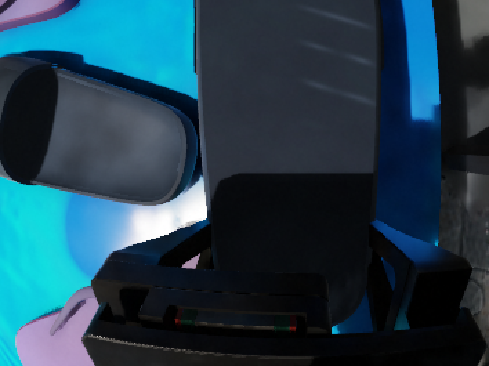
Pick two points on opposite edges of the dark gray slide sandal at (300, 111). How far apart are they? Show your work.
Physical size ≈ 8.4 cm
Endpoints: (199, 111), (381, 111)
Size in pixels = 381 − 199 = 182 px
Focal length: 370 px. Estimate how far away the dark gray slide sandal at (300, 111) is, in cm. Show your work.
Depth = focal length × physical size / size in pixels = 370 × 8.4 / 182 = 17.1 cm
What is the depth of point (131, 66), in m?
0.252
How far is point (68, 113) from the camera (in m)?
0.236
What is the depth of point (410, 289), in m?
0.101
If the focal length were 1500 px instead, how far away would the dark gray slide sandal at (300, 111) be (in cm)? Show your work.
Depth = focal length × physical size / size in pixels = 1500 × 8.4 / 182 = 69.2 cm
